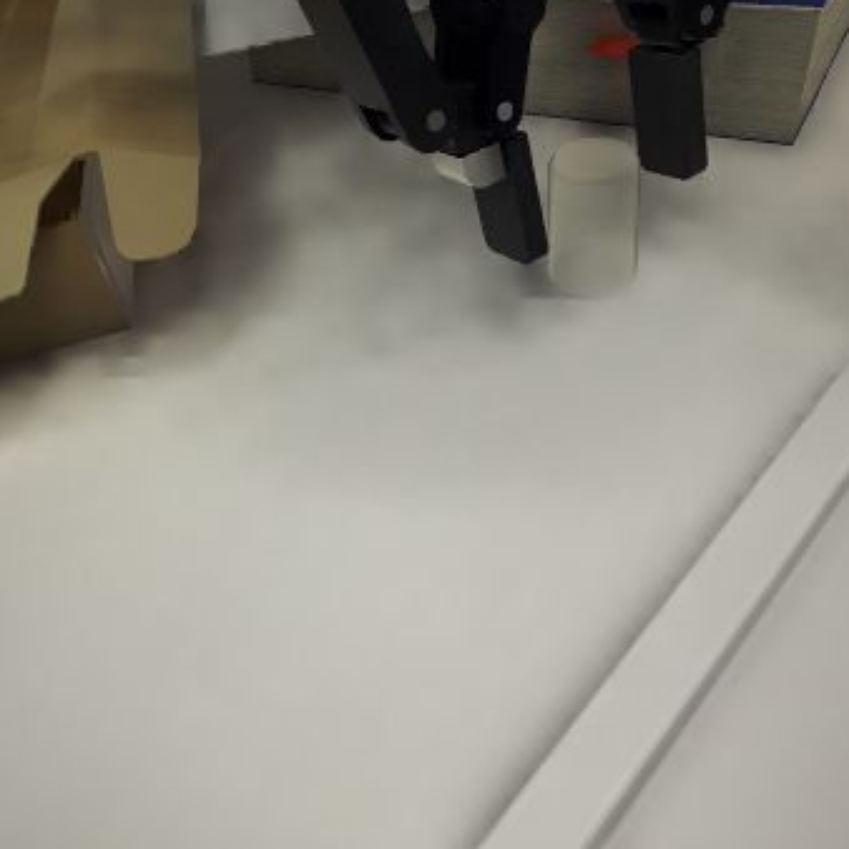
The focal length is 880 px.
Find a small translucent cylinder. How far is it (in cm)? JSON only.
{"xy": [604, 232], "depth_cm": 24.8}
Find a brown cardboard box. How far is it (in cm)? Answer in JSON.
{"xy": [66, 74], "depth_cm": 29.1}
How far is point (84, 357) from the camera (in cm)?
28.6
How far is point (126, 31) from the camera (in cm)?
31.3
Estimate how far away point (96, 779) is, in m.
0.183
